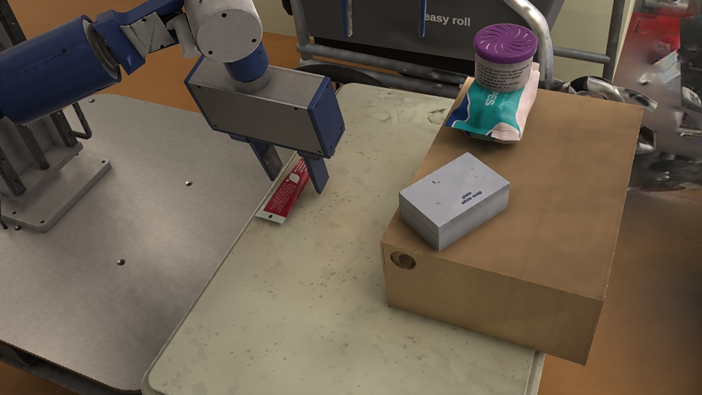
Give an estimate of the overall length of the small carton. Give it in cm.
9.4 cm
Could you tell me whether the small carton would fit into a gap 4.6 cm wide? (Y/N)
N
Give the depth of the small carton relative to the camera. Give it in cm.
59.9 cm
